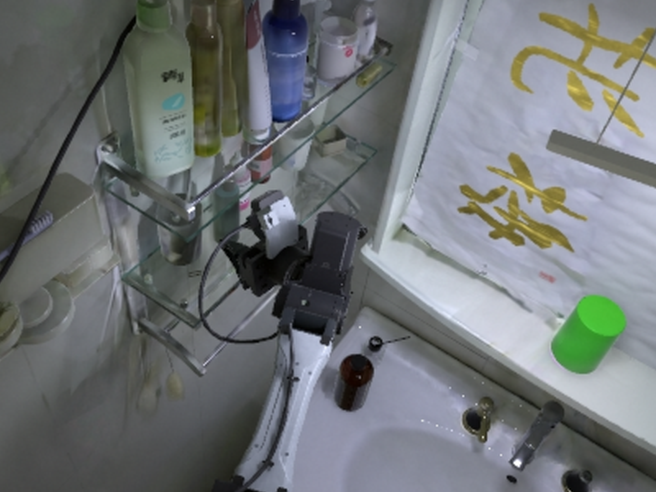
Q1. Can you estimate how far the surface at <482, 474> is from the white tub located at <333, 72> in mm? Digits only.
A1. 902

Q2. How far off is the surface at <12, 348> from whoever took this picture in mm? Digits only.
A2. 746

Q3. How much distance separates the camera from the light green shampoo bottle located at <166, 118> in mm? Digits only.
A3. 797

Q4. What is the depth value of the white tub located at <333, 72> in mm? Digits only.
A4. 1004

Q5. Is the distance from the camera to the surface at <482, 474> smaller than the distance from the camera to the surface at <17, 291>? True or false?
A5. False

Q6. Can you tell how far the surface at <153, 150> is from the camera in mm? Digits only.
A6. 821

